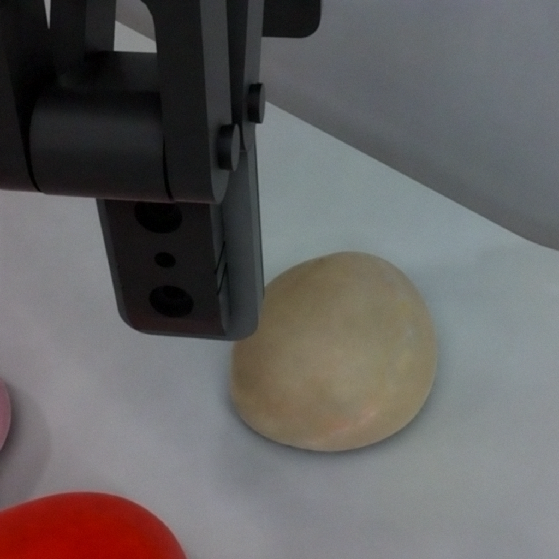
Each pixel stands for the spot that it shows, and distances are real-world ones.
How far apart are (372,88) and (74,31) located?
30.3 centimetres

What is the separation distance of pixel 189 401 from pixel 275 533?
0.054 meters

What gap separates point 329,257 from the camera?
27.8cm

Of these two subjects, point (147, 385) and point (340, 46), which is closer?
point (147, 385)

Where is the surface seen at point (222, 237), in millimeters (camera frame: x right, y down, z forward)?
(-8, -6, 139)

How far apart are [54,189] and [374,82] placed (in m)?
0.317

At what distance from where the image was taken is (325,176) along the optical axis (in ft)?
1.264

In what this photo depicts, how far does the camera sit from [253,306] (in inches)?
5.89

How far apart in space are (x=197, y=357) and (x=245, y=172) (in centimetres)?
19.1

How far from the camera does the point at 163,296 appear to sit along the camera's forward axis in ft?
0.471

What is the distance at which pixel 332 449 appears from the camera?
10.91 inches

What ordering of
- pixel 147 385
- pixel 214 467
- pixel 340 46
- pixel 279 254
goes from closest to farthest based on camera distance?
pixel 214 467 → pixel 147 385 → pixel 279 254 → pixel 340 46

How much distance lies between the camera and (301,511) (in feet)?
0.899

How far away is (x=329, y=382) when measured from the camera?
25.6 cm

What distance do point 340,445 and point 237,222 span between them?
5.82 inches

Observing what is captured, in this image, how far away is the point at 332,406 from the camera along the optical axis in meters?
0.259

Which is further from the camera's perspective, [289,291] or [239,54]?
[289,291]

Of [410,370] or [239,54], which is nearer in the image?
[239,54]

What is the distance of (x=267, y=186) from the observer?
0.382 metres

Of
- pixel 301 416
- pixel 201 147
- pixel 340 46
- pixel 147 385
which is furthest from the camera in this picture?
pixel 340 46

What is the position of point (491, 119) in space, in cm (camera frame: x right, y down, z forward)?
(7.9, -6.0, 37.2)

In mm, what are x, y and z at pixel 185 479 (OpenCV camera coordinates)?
(-27, 57, 283)

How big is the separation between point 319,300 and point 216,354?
0.065m
